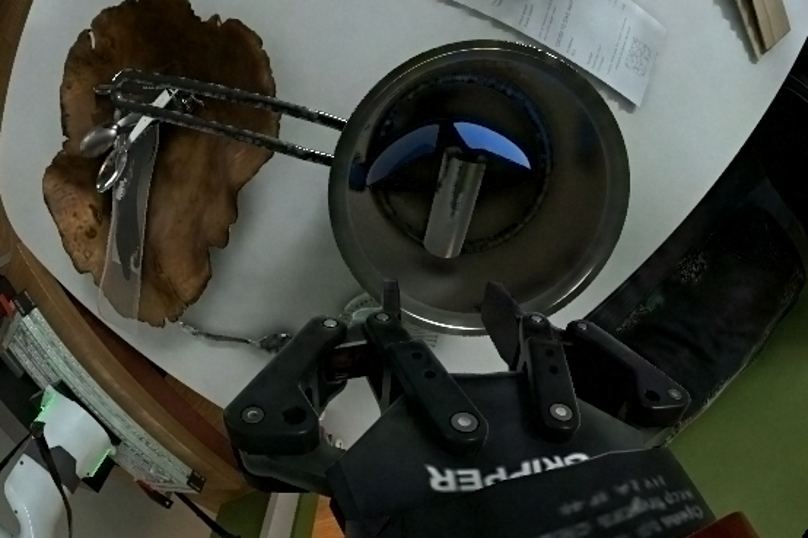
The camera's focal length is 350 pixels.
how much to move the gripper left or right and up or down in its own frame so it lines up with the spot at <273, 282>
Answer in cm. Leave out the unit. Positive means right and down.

[-13.5, 6.0]

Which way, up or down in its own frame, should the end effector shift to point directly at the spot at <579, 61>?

up

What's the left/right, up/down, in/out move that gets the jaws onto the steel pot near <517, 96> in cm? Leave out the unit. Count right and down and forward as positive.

[7.6, -11.2, 10.7]

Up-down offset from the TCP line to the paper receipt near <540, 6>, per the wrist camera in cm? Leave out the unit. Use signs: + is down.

-19.0

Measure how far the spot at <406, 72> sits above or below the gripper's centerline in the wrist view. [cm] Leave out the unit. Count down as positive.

-10.8

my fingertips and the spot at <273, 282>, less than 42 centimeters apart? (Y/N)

Y

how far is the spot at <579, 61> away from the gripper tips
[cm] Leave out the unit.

22.2

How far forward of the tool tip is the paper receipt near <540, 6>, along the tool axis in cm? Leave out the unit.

9.9

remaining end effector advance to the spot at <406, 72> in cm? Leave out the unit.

1.3

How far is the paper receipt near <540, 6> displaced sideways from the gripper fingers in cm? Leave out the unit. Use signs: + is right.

9.4

